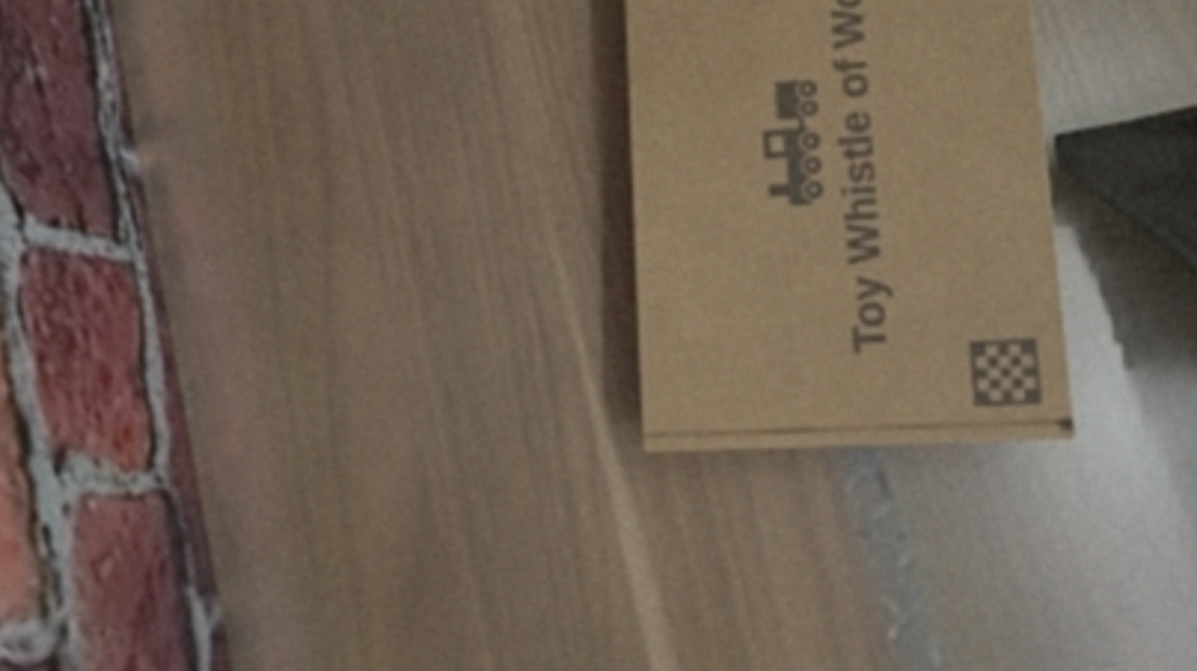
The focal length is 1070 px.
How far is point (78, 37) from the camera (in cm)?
46.3
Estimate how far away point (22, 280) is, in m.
0.393
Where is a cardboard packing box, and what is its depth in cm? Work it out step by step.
Pixel: (824, 13)
Opposite edges: (629, 157), (1045, 137)
Size in pixels = sqrt((1045 - 629)^2 + (157 - 137)^2) = 416 px
Physical size: about 14.3 cm
Depth = focal length * physical size / size in pixels = 1070 * 14.3 / 416 = 36.8 cm
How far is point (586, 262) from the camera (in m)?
0.449
